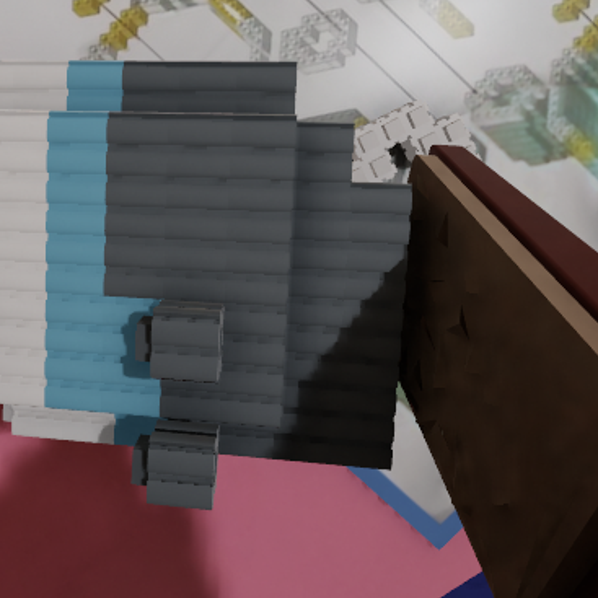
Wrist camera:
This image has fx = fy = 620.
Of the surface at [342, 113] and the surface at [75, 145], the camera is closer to the surface at [75, 145].
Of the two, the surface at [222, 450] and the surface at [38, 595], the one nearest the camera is the surface at [222, 450].
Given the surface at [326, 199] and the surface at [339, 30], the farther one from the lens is the surface at [339, 30].
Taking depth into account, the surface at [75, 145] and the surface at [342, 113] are 90mm apart.
